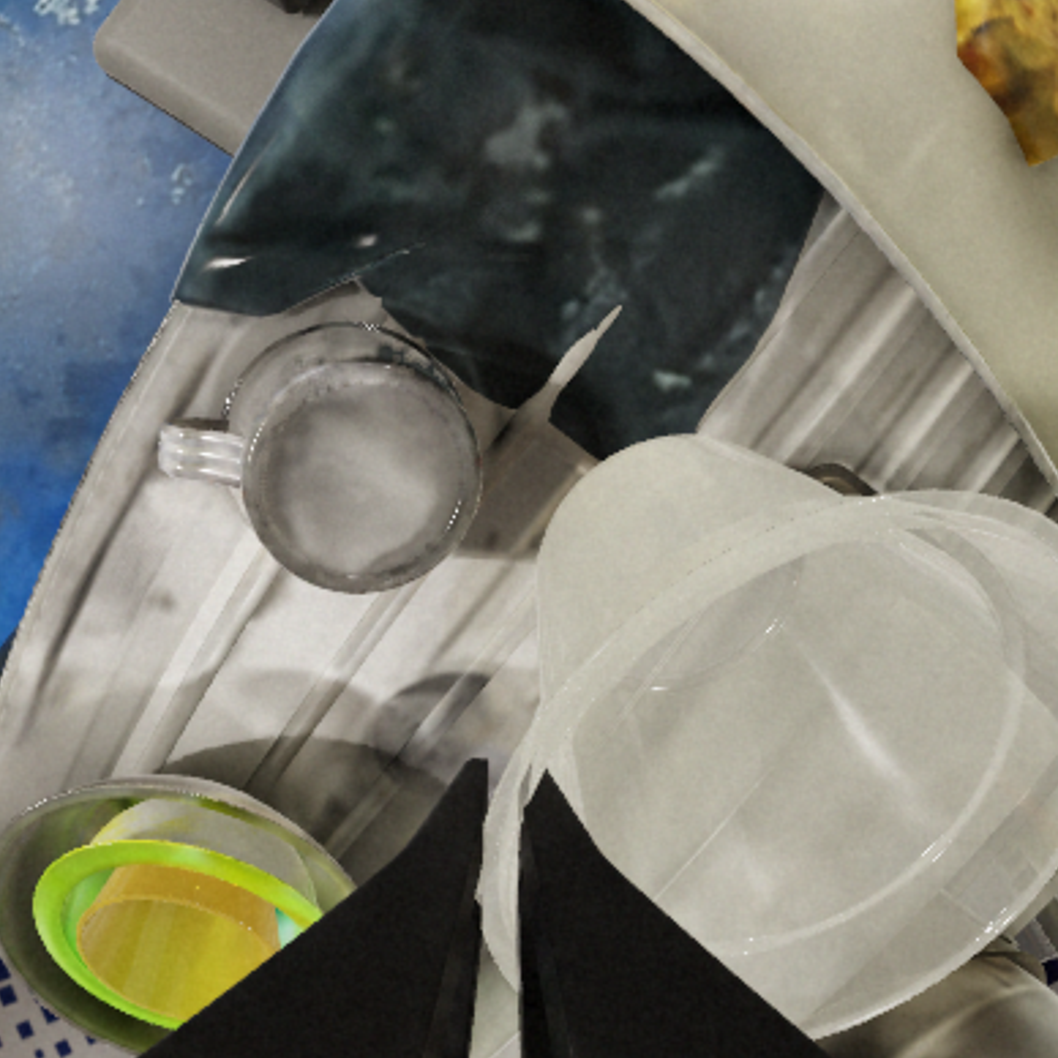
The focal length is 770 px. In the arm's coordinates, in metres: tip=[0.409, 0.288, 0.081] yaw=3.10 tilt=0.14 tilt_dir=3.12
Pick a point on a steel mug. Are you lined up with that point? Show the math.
Steel mug: pixel (355, 418)
Spot straight below the gripper: (451, 506)
Gap right in the picture ≈ -0.026 m
Gap up in the picture ≈ 0.028 m
Picture right, in the arm's axes = (cos(yaw), sin(yaw)) = (cos(3.10), sin(3.10)) = (-0.999, 0.042)
Picture up, in the arm's axes = (-sin(yaw), cos(yaw)) = (-0.042, -0.999)
Move = gap right × picture right + gap up × picture up = -0.026 × (-0.999, 0.042) + 0.028 × (-0.042, -0.999) = (0.025, -0.029) m
Goal = tip + move = (0.409, 0.288) + (0.025, -0.029) = (0.434, 0.259) m
Distance to move = √(0.025² + (-0.029)²) = 0.038 m
Lined up (within 0.02 m)? 0.038 ≥ 0.02, so no
